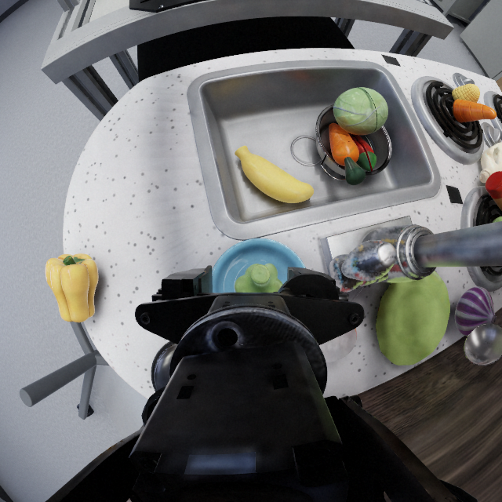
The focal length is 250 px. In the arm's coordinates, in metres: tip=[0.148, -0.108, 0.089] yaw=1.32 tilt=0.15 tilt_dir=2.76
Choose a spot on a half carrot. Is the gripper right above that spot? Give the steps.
Half carrot: pixel (459, 110)
Going straight down, the gripper lands at: (249, 283)
Error right in the picture ~ 0.258 m
Error up in the picture ~ 0.195 m
Picture right, in the arm's axes = (cos(yaw), sin(yaw)) = (cos(1.32), sin(1.32)) = (0.248, 0.969)
Picture up, in the arm's axes = (-sin(yaw), cos(yaw)) = (-0.969, 0.248)
Move = error right * picture right + error up * picture up = 0.258 * (0.248, 0.969) + 0.195 * (-0.969, 0.248) = (-0.125, 0.298) m
Target = tip + move = (0.148, -0.108) + (-0.125, 0.298) = (0.023, 0.190) m
Distance to move = sqrt((-0.125)**2 + 0.298**2) = 0.323 m
Lined up (within 0.02 m)? 0.323 >= 0.02, so no
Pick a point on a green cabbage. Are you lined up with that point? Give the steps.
Green cabbage: pixel (356, 106)
Going straight down, the gripper lands at: (249, 283)
Error right in the picture ~ 0.113 m
Error up in the picture ~ 0.178 m
Picture right, in the arm's axes = (cos(yaw), sin(yaw)) = (cos(1.32), sin(1.32)) = (0.248, 0.969)
Picture up, in the arm's axes = (-sin(yaw), cos(yaw)) = (-0.969, 0.248)
Move = error right * picture right + error up * picture up = 0.113 * (0.248, 0.969) + 0.178 * (-0.969, 0.248) = (-0.144, 0.154) m
Target = tip + move = (0.148, -0.108) + (-0.144, 0.154) = (0.004, 0.046) m
Distance to move = sqrt((-0.144)**2 + 0.154**2) = 0.211 m
Lined up (within 0.02 m)? 0.211 >= 0.02, so no
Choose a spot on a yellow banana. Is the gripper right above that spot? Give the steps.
Yellow banana: pixel (260, 171)
Going straight down, the gripper lands at: (249, 283)
Error right in the picture ~ 0.013 m
Error up in the picture ~ 0.111 m
Picture right, in the arm's axes = (cos(yaw), sin(yaw)) = (cos(1.32), sin(1.32)) = (0.248, 0.969)
Picture up, in the arm's axes = (-sin(yaw), cos(yaw)) = (-0.969, 0.248)
Move = error right * picture right + error up * picture up = 0.013 * (0.248, 0.969) + 0.111 * (-0.969, 0.248) = (-0.104, 0.040) m
Target = tip + move = (0.148, -0.108) + (-0.104, 0.040) = (0.044, -0.068) m
Distance to move = sqrt((-0.104)**2 + 0.040**2) = 0.111 m
Lined up (within 0.02 m)? 0.111 >= 0.02, so no
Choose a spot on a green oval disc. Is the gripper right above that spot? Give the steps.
Green oval disc: pixel (417, 332)
Going straight down, the gripper lands at: (249, 283)
Error right in the picture ~ 0.174 m
Error up in the picture ~ -0.061 m
Picture right, in the arm's axes = (cos(yaw), sin(yaw)) = (cos(1.32), sin(1.32)) = (0.248, 0.969)
Picture up, in the arm's axes = (-sin(yaw), cos(yaw)) = (-0.969, 0.248)
Move = error right * picture right + error up * picture up = 0.174 * (0.248, 0.969) + (-0.061) * (-0.969, 0.248) = (0.102, 0.153) m
Target = tip + move = (0.148, -0.108) + (0.102, 0.153) = (0.250, 0.045) m
Distance to move = sqrt(0.102**2 + 0.153**2) = 0.184 m
Lined up (within 0.02 m)? 0.184 >= 0.02, so no
